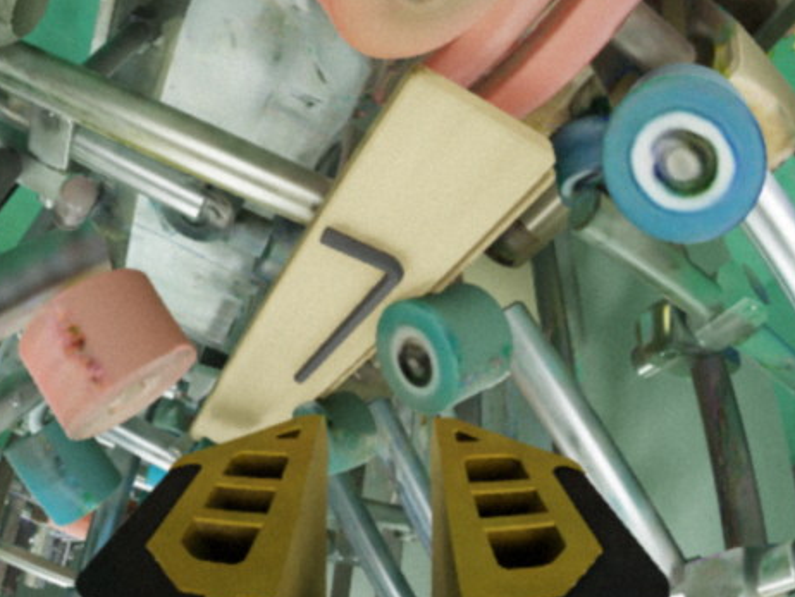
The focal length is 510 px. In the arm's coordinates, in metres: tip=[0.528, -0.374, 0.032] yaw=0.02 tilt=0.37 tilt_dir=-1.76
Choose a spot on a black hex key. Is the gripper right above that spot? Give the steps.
Black hex key: at (375, 293)
Spot straight below the gripper: (402, 196)
Gap right in the image ≈ -0.010 m
Gap up in the image ≈ -0.046 m
Image right, in the arm's axes = (cos(yaw), sin(yaw)) = (cos(0.02), sin(0.02)) = (1.000, 0.020)
Image up, in the arm's axes = (-sin(yaw), cos(yaw)) = (-0.020, 1.000)
Move = gap right × image right + gap up × image up = -0.010 × (1.000, 0.020) + (-0.046) × (-0.020, 1.000) = (-0.009, -0.046) m
Target = tip + move = (0.528, -0.374) + (-0.009, -0.046) = (0.519, -0.420) m
Distance to move = √((-0.009)² + (-0.046)²) = 0.047 m
Lined up (within 0.02 m)? 0.047 ≥ 0.02, so no
